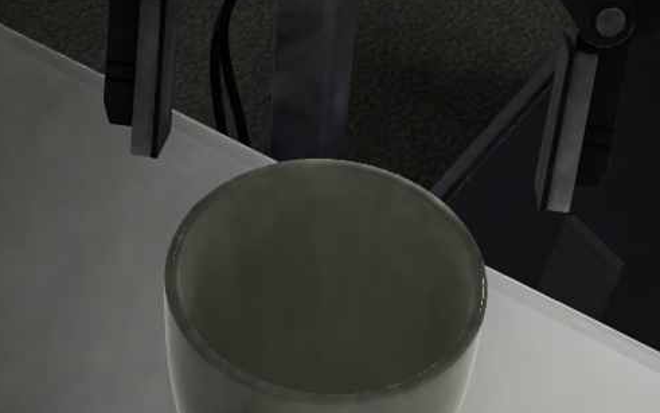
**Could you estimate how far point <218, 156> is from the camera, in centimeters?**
48.2

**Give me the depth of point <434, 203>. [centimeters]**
32.8

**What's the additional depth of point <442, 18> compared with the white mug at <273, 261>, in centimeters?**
161.2

